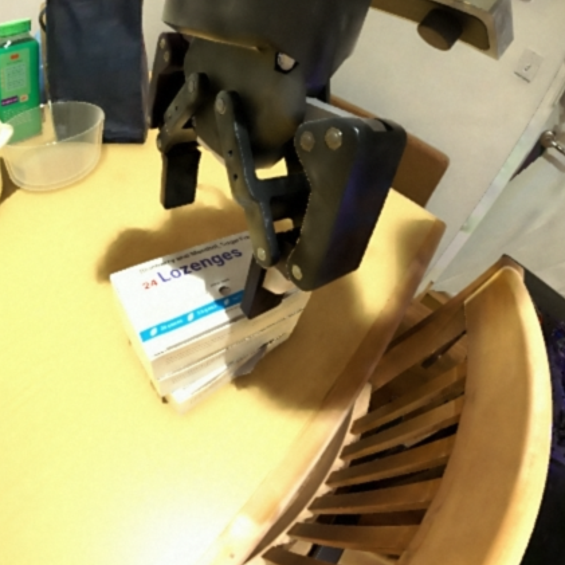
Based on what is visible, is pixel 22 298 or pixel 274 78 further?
pixel 22 298

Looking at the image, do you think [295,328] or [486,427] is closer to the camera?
[486,427]

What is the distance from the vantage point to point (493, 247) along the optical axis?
1280 mm

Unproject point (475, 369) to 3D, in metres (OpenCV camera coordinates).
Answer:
(0.182, 0.084, 0.277)

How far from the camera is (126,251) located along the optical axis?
1.054ft

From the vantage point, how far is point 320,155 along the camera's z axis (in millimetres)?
89

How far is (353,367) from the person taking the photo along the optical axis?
29.7cm

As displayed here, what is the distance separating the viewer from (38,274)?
27.2cm

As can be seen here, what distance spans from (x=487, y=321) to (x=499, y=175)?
1.017 m

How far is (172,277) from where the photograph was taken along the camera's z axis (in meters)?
0.199

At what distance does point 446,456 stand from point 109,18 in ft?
2.073

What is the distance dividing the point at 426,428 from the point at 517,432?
13.4cm

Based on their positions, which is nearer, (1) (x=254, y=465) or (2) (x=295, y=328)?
(1) (x=254, y=465)

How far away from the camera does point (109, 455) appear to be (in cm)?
19.5

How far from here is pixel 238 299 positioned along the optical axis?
0.201 metres

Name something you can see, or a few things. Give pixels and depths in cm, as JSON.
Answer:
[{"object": "wooden chair", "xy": [491, 479], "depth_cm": 16.2}, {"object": "small white box", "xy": [183, 396], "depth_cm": 21.4}, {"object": "clear bowl", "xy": [75, 141], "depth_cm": 32.2}, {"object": "dark blue bag", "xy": [82, 27], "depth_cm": 31.6}]

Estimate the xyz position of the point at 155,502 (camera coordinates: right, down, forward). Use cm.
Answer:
(-8.8, 14.6, 18.3)

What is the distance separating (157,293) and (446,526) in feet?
0.766
